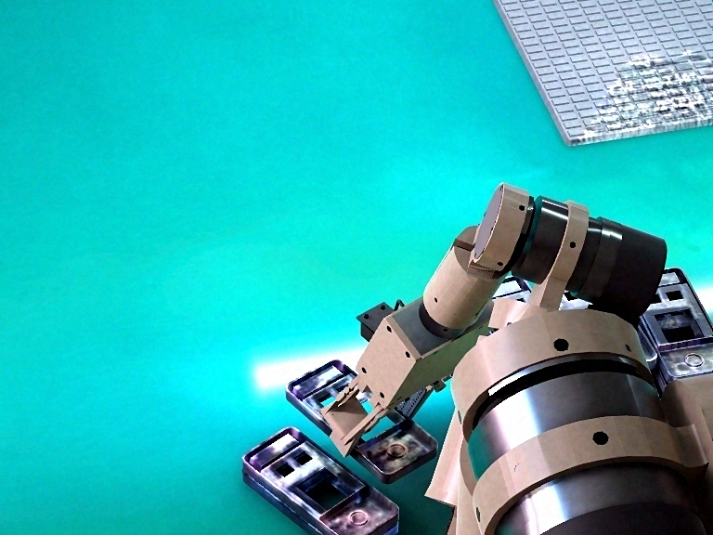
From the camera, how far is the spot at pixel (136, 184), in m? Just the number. 2.2
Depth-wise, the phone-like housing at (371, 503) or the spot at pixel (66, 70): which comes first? phone-like housing at (371, 503)
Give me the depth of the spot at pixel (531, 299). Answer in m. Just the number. 1.6
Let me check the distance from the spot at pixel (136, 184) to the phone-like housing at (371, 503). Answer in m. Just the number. 0.5
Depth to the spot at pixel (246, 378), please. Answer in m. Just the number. 2.0
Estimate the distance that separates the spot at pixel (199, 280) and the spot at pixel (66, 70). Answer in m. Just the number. 0.3
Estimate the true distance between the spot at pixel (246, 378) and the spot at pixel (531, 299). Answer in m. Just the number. 0.4
